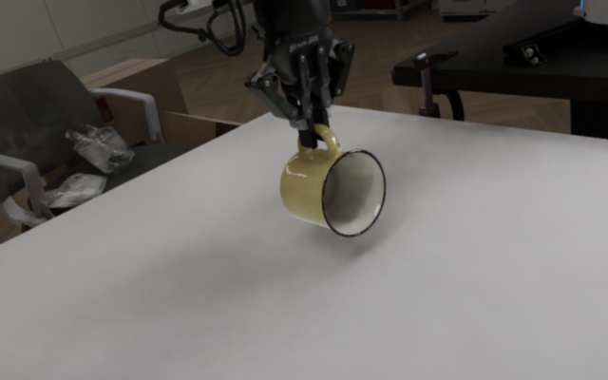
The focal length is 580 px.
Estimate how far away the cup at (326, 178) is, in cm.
65.7
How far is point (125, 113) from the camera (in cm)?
238.6
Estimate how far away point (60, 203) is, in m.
1.750
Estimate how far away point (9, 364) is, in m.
0.627
